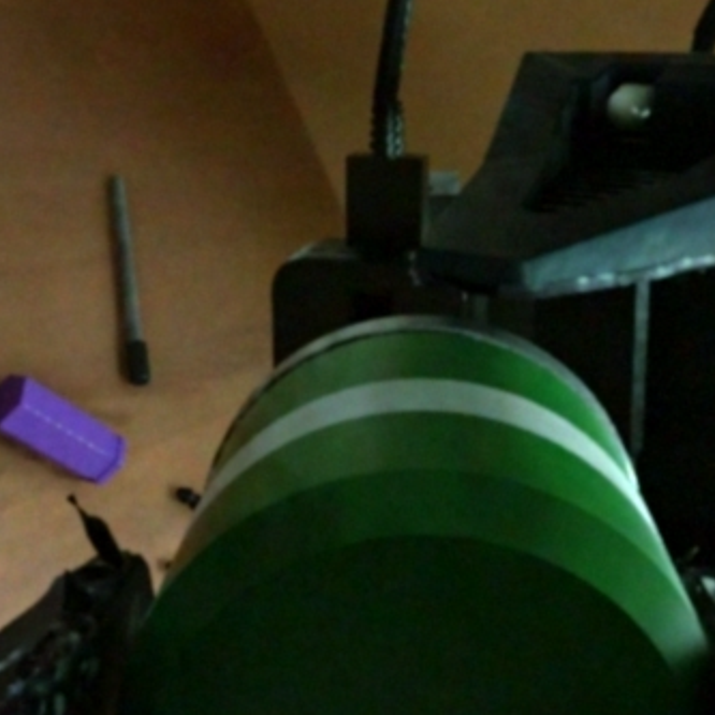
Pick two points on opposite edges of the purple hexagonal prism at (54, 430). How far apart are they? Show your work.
Actual size ≈ 2.6 cm
Endpoints: (40, 455), (70, 403)
Size in the image = sqrt((70 - 40)^2 + (455 - 403)^2) = 60 px
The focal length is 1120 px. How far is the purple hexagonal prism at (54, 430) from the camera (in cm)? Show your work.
Distance = focal length * actual size / size in the image = 1120 * 2.6 / 60 = 48.5 cm
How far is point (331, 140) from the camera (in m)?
0.927
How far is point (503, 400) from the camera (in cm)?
9.4
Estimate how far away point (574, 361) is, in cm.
20.0
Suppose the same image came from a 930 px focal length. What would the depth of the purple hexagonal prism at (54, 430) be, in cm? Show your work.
Distance = focal length * actual size / size in the image = 930 * 2.6 / 60 = 40.3 cm
